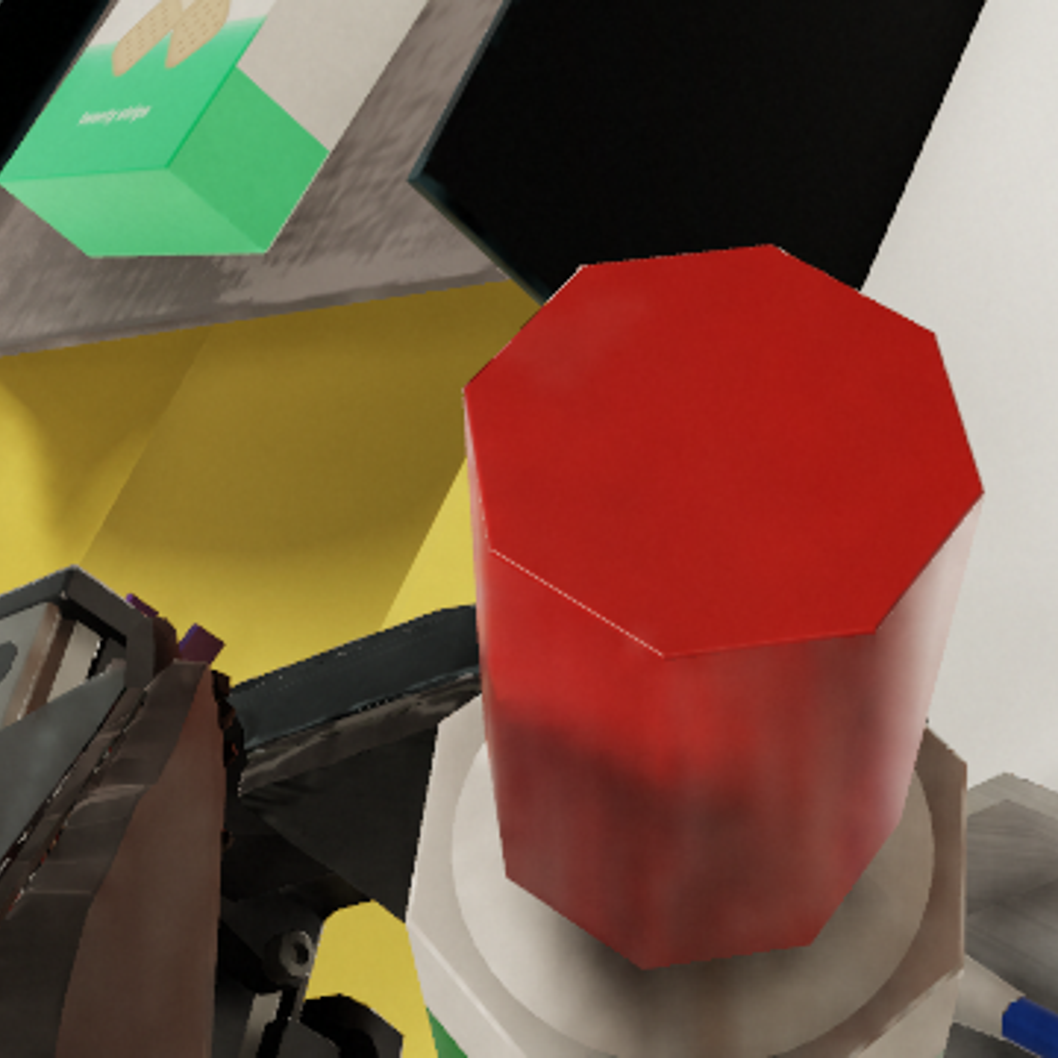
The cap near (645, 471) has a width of 22 millimetres.
